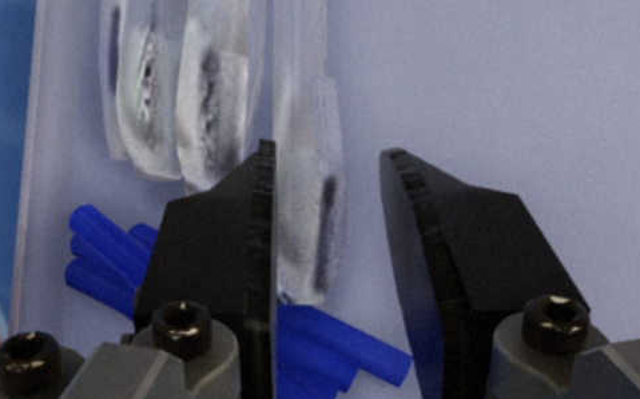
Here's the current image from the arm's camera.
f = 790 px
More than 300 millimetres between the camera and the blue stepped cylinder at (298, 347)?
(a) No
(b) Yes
a
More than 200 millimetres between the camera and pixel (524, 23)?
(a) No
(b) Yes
a
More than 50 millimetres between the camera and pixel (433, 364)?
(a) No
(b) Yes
b
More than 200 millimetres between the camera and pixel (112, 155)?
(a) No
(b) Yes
a
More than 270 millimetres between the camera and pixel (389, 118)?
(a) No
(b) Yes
a
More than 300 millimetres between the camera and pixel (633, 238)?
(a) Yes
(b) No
b
